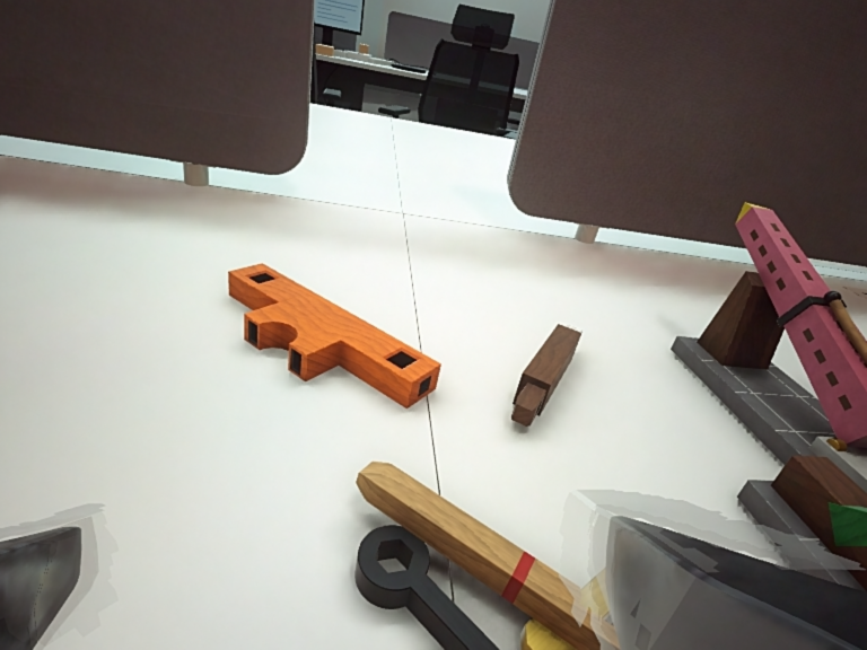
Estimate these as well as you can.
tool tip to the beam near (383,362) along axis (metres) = 0.170
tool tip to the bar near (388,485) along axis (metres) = 0.098
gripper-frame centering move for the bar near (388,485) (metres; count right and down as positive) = (-0.003, 0.027)
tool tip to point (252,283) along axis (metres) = 0.217
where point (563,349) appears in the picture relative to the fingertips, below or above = above
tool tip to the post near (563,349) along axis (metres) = 0.205
